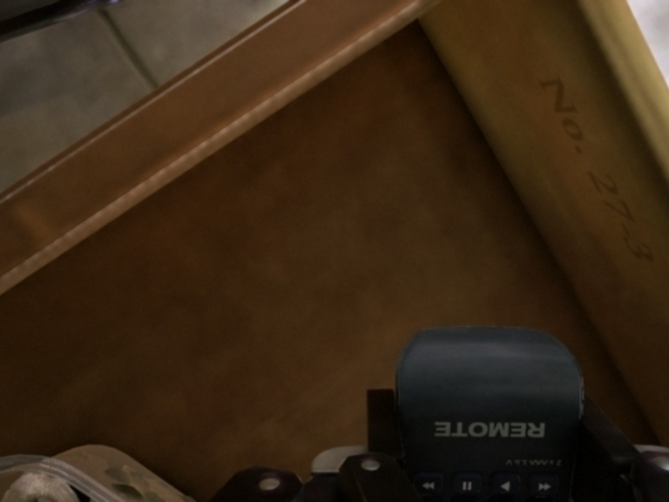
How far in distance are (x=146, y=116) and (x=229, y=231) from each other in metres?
0.142

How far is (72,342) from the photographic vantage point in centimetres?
26.6

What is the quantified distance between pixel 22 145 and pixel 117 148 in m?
0.805

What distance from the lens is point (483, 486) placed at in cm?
14.6

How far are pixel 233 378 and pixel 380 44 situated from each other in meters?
0.156

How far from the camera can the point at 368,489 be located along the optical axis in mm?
108

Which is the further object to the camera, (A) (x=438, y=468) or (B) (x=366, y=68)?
(B) (x=366, y=68)

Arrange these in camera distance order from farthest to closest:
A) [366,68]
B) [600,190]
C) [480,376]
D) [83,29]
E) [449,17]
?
1. [83,29]
2. [366,68]
3. [449,17]
4. [600,190]
5. [480,376]

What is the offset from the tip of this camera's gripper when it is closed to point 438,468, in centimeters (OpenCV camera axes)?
(-1.2, 0.6, -1.8)

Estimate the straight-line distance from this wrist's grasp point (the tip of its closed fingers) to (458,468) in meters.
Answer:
0.020

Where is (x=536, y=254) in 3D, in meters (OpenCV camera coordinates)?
(0.091, 0.002, 0.277)

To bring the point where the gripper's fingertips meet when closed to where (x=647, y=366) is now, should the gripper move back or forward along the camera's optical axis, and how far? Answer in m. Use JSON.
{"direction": "forward", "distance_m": 0.085}

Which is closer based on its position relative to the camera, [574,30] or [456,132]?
[574,30]

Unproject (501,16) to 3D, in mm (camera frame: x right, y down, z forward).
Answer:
(49, -68, 180)

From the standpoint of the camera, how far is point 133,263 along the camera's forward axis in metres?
0.262

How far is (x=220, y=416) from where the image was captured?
278 millimetres

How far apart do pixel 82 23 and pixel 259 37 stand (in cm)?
79.2

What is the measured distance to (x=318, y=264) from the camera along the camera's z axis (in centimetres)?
26.9

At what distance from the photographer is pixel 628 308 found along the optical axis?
228 millimetres

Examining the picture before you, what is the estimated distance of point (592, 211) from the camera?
20.4 cm

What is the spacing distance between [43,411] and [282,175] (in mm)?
144

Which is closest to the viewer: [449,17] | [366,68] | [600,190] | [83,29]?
[600,190]

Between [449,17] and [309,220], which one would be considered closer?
[449,17]

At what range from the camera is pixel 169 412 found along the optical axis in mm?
276

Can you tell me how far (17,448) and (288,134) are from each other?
0.585ft

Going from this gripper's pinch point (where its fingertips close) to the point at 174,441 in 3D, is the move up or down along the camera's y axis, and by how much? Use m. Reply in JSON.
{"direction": "down", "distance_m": 0.039}

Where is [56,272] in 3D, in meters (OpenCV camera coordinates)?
(-0.114, 0.009, 0.259)
